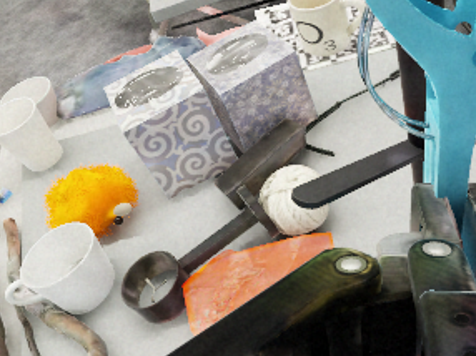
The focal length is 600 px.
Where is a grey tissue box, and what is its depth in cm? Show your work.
Pixel: (163, 127)
Opposite edges: (142, 68), (199, 183)
Size in the image = √((199 - 142)² + (183 - 68)²) = 128 px
Physical size ≈ 17.2 cm
Distance from the camera = focal length · physical size / size in the image = 600 · 17.2 / 128 = 80.6 cm
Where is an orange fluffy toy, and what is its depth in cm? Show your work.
Pixel: (94, 205)
Opposite edges: (45, 202), (138, 202)
Size in the image = 138 - 45 = 93 px
Physical size ≈ 11.3 cm
Distance from the camera = focal length · physical size / size in the image = 600 · 11.3 / 93 = 72.9 cm
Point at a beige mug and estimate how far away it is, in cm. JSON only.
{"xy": [325, 0], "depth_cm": 97.6}
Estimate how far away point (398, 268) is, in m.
0.126
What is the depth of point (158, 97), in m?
0.746
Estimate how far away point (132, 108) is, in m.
0.742
